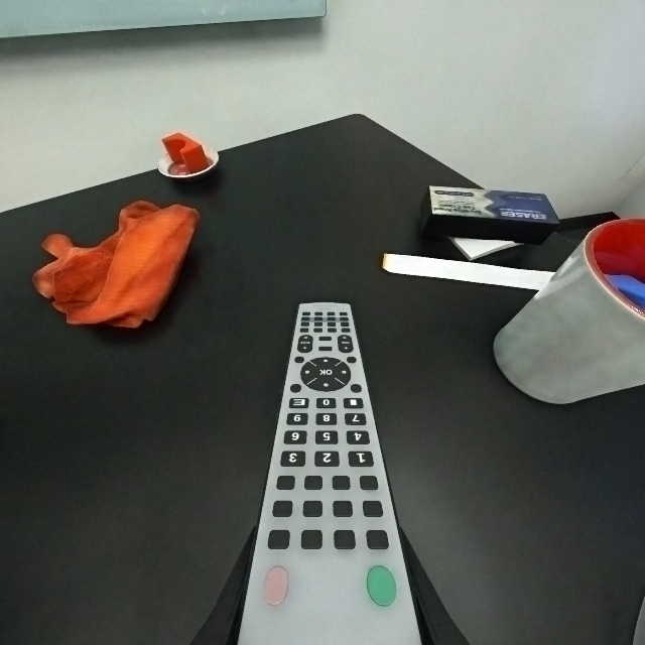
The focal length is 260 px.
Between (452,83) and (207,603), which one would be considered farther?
(452,83)

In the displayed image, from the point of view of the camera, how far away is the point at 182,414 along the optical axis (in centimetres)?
20.3

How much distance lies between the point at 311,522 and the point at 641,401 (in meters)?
0.281

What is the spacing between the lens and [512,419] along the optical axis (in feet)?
0.648

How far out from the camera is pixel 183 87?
27.55 inches

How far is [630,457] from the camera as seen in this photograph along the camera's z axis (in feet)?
0.601

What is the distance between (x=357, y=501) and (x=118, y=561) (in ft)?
0.570

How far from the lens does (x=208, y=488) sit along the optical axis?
177 millimetres

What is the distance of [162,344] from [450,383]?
0.256 meters

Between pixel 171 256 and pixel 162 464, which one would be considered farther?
pixel 171 256

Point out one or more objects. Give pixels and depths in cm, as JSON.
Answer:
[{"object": "orange block", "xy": [182, 152], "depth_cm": 34.5}, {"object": "white mug", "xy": [604, 343], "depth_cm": 13.8}, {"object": "remote control", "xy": [343, 556], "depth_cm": 7.8}, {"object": "eraser box", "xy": [469, 212], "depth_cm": 27.1}, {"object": "orange cloth", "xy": [146, 254], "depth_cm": 25.4}]

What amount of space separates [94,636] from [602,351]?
320mm

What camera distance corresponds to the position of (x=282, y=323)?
247 millimetres

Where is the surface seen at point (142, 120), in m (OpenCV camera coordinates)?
(-0.519, -0.583, 0.743)

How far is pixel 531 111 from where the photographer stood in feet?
2.989

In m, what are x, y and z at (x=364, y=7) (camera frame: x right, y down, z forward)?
(0.103, -0.778, 0.637)

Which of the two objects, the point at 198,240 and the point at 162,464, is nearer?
the point at 162,464

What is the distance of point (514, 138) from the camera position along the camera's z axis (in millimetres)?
983
